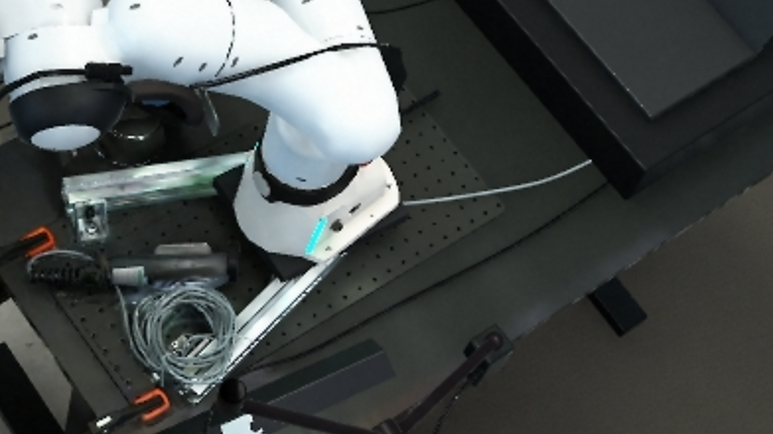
The span of the coiled grey cable located at 154,330 from edge to edge is 0.4 feet.
